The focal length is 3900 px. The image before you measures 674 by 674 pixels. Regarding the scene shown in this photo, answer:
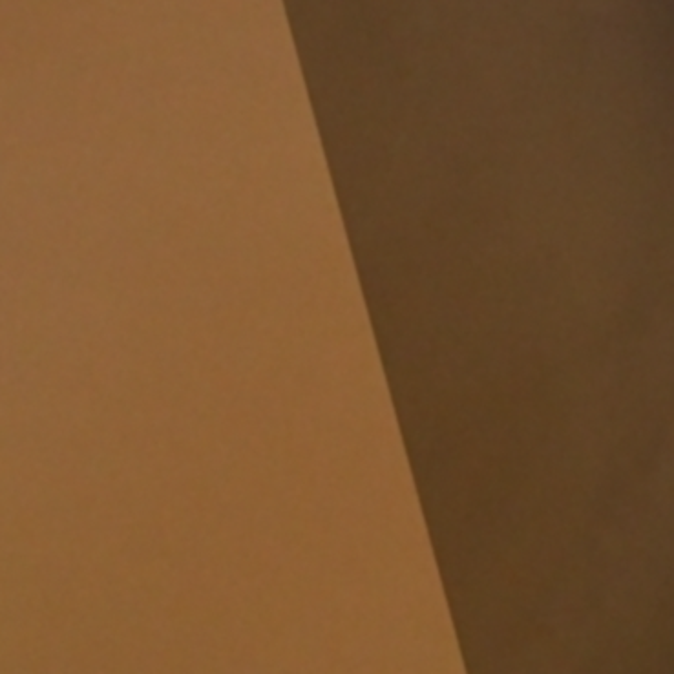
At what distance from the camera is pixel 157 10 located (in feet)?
1.049

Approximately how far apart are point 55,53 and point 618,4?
0.060m

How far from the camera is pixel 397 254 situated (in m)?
0.321

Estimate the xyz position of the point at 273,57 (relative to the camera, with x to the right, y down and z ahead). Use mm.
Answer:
(-5, -22, 313)

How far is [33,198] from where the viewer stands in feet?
1.107

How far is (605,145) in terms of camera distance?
1.169ft

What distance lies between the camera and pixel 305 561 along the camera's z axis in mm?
330

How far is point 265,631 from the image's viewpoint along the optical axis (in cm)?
33.6

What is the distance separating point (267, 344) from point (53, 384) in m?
0.028

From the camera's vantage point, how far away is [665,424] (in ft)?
1.179

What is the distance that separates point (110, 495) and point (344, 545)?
27mm

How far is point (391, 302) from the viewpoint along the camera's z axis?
1.046 ft

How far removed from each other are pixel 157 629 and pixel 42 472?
0.058ft

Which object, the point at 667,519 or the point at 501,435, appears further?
the point at 667,519

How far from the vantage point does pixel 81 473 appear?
345mm

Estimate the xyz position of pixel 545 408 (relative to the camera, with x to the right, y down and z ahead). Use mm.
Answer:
(18, 6, 339)

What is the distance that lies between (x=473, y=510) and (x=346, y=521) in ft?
0.035

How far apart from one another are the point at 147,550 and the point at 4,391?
0.020 metres

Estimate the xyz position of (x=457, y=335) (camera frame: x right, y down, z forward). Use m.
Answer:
(0.010, 0.000, 0.328)
